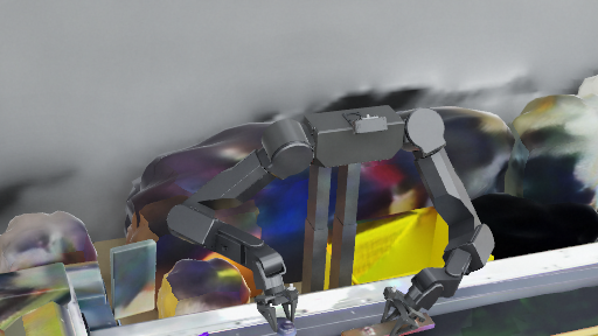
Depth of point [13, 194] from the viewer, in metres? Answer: Around 4.34 m.
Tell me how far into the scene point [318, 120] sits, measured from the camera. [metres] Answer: Around 2.86 m.
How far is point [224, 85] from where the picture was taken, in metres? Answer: Around 4.45 m.
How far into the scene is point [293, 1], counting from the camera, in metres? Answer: Around 4.37 m.
